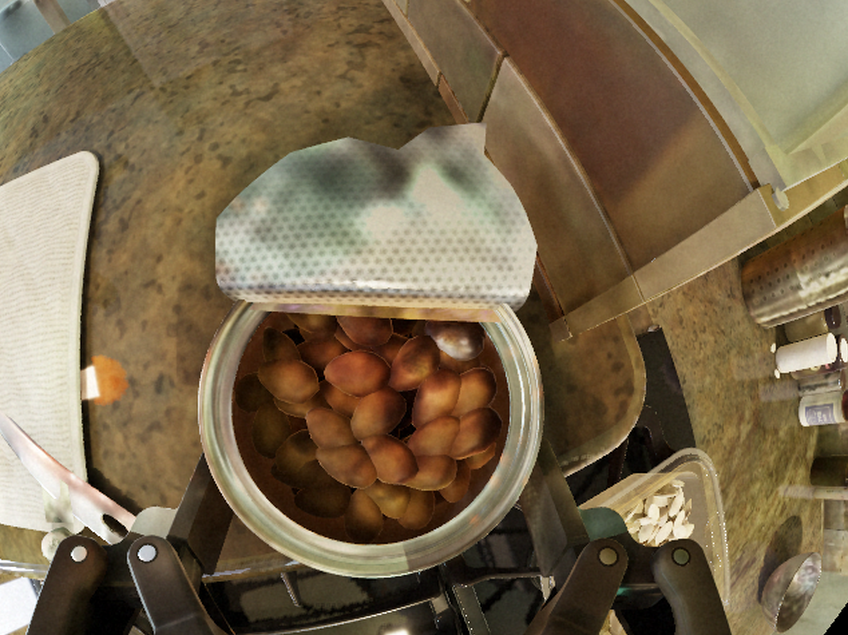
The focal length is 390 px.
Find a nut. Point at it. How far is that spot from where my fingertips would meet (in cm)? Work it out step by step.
Where the fingertips would meet: at (378, 432), depth ≈ 11.8 cm
Nut: at (347, 376), depth ≈ 9.8 cm
Forward = object depth - fingertip depth = 9.8 - 11.8 = -2.0 cm
Right of the fingertips ≈ -0.8 cm
Down from the fingertips ≈ -2.3 cm
Straight-line distance = sqrt(forward^2 + right^2 + down^2) = sqrt((-2.0)^2 + (-0.8)^2 + (-2.3)^2) = 3.2 cm
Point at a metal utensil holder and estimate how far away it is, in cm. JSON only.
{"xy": [796, 266], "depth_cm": 25.4}
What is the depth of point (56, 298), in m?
0.148
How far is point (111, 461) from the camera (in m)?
0.135
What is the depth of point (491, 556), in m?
0.268
